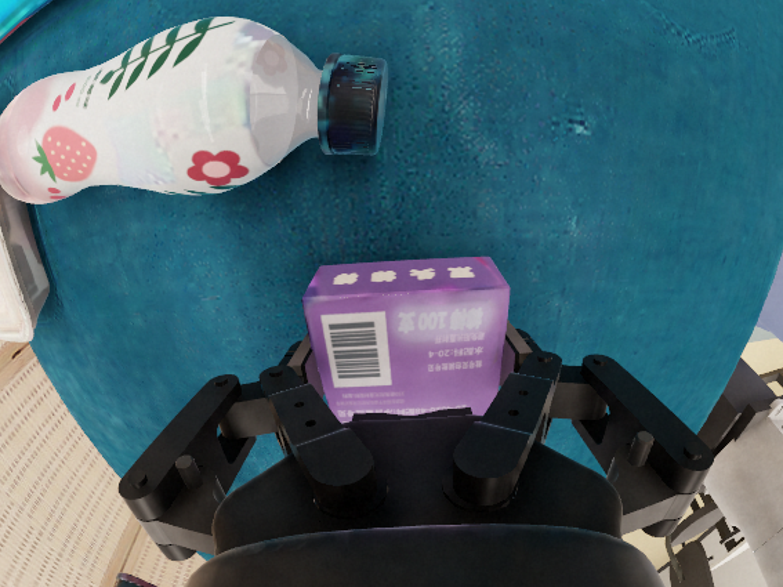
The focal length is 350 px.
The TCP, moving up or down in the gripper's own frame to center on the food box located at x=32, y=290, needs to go 3 cm up.
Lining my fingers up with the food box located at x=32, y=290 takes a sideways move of 28 cm to the left.
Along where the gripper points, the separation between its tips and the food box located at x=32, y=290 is 1 cm.
